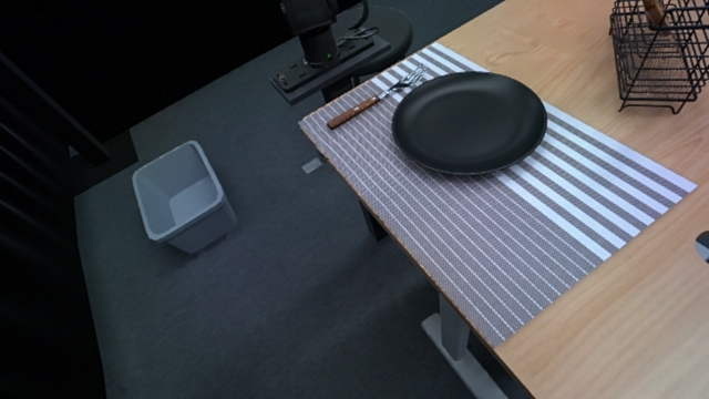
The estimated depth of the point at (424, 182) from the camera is 48.8 cm.
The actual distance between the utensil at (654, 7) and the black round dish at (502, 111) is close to 19.6 cm.
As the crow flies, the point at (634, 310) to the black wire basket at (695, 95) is 29.3 cm.
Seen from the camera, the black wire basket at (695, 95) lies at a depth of 44.3 cm.
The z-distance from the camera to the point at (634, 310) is 35.1 cm.
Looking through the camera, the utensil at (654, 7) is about 35.6 cm away.
